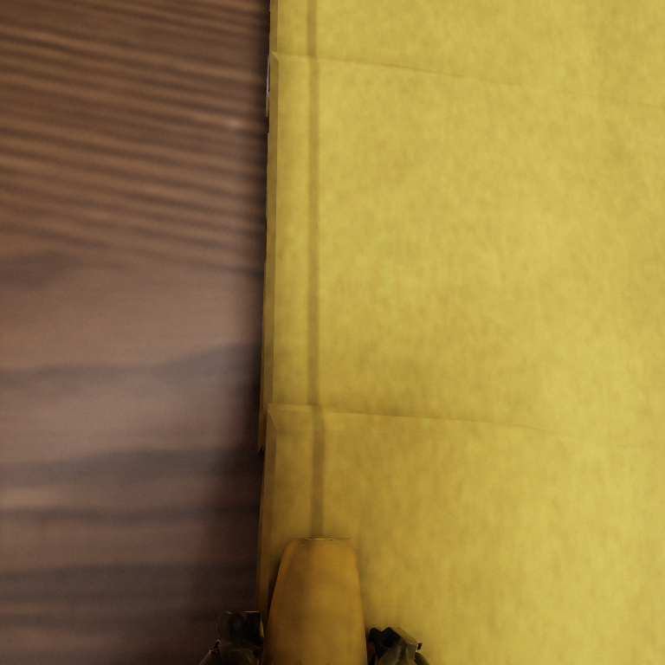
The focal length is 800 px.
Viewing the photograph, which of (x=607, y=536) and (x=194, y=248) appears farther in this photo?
(x=194, y=248)

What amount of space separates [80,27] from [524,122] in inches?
3.21

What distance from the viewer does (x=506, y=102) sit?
5.32 inches

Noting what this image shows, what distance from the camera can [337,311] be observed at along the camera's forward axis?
0.12m

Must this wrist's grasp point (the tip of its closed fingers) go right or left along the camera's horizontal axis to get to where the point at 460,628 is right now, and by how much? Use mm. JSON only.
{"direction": "right", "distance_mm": 19}

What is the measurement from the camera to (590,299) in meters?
0.13

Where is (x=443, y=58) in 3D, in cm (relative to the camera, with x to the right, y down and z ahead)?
(1.9, -4.7, 13.6)

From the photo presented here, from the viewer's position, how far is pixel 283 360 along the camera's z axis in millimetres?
115

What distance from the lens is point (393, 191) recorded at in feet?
0.41

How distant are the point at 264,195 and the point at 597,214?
0.06m

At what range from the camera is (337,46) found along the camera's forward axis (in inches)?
5.29

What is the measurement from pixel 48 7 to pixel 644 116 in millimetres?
109

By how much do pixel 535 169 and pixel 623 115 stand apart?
21 millimetres

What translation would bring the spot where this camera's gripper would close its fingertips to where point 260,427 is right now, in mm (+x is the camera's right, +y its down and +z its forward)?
(-8, -29, 21)

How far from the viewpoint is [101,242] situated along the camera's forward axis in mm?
140

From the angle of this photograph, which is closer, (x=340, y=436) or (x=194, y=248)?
(x=340, y=436)

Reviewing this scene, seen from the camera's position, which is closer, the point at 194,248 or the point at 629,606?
the point at 629,606

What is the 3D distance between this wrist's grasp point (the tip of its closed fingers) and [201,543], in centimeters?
4.5

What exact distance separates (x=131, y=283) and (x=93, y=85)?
0.04 m

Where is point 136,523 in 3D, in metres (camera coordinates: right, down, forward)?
(-0.033, 0.032, 0.134)

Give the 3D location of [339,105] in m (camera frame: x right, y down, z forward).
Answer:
(0.001, -0.037, 0.129)

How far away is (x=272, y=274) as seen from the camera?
0.392 feet

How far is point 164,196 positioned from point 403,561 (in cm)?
7.7

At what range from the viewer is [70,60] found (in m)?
0.14
